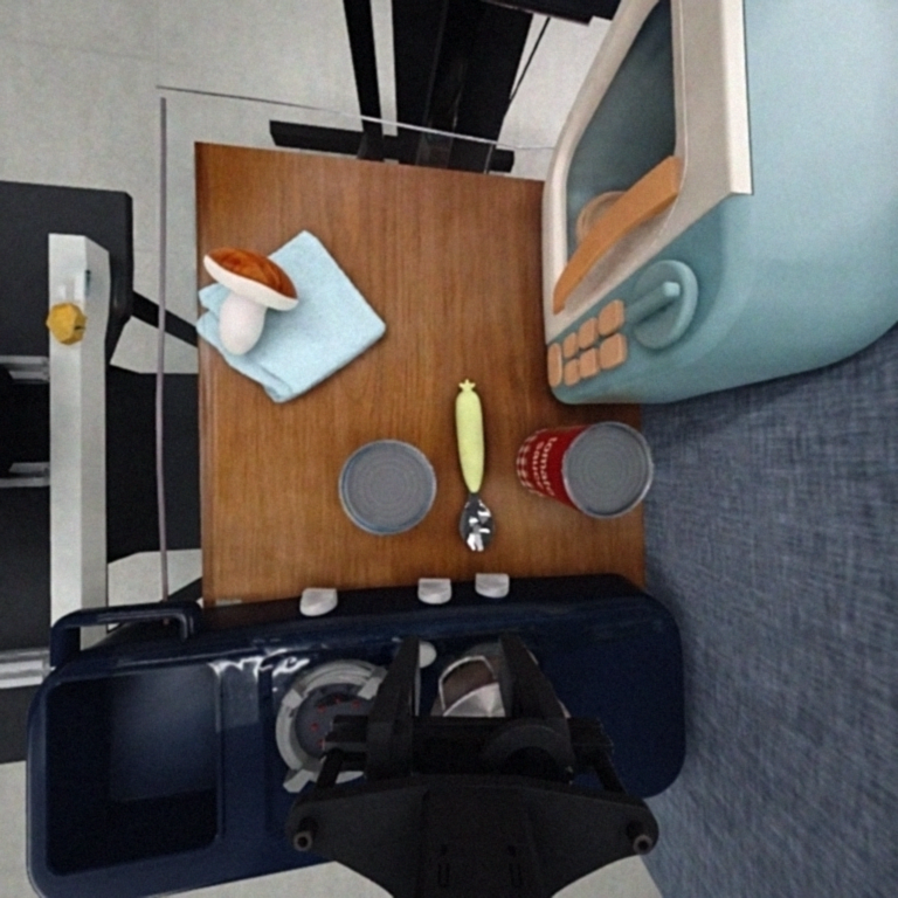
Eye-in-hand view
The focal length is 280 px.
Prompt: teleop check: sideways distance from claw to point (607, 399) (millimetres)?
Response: Close to 124mm right.

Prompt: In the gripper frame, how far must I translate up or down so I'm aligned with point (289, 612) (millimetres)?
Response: You'd move 17mm down.

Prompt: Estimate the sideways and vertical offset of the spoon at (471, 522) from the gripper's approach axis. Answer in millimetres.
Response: Move the gripper 16mm right and 42mm up.

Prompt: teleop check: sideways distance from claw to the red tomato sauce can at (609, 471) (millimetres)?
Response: Close to 105mm right.

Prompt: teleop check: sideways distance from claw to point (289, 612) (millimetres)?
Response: Close to 128mm left.

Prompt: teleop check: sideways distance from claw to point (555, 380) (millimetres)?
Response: Close to 90mm right.

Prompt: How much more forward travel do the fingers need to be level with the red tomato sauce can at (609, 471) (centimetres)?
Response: About 4.5cm, forward only.

